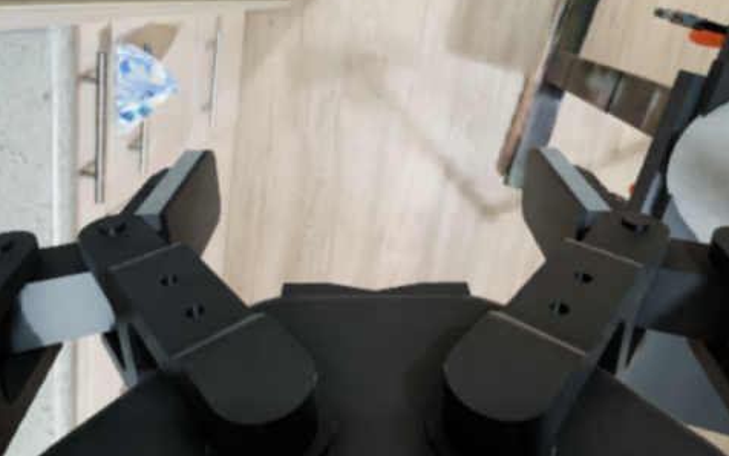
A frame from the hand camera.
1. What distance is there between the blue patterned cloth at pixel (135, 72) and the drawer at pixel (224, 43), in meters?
0.426 meters
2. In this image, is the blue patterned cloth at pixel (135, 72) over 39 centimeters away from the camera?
Yes
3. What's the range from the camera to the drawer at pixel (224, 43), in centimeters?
112.5 centimeters
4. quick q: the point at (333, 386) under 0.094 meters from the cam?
Yes
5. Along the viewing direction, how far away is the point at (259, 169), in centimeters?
150.3 centimeters
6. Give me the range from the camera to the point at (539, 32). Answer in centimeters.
128.5 centimeters
